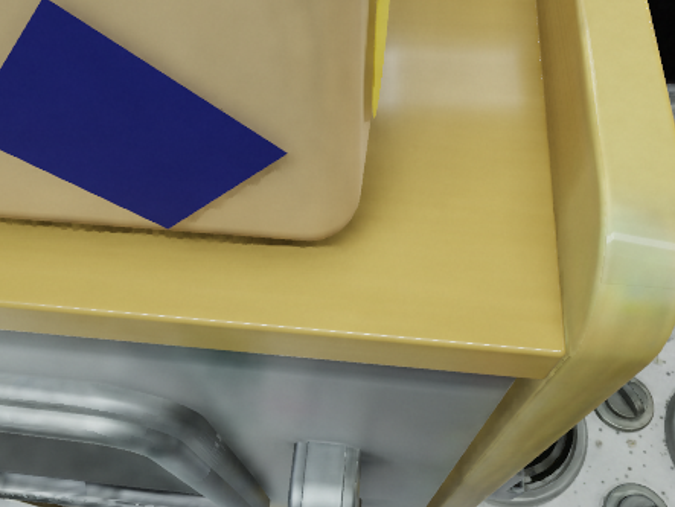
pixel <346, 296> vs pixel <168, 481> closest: pixel <346, 296>
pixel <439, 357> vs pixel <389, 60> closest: pixel <439, 357>
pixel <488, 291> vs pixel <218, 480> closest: pixel <488, 291>
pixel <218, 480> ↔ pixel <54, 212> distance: 12 centimeters
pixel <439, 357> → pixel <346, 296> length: 2 centimeters
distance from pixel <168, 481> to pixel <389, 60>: 21 centimeters
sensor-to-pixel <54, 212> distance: 9 centimeters
